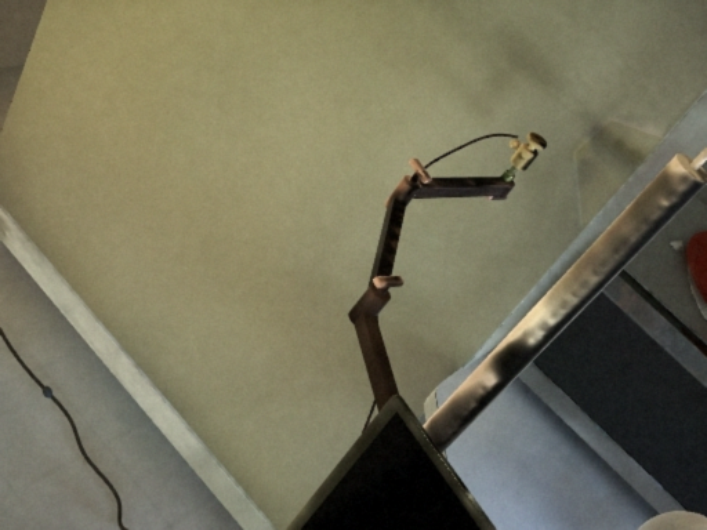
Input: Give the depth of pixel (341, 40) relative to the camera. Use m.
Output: 1.70
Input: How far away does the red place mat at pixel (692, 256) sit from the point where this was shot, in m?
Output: 1.73
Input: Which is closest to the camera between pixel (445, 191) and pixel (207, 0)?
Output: pixel (445, 191)
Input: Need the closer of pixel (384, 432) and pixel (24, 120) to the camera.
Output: pixel (384, 432)
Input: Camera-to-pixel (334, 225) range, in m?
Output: 1.82
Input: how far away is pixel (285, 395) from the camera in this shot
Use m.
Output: 2.02
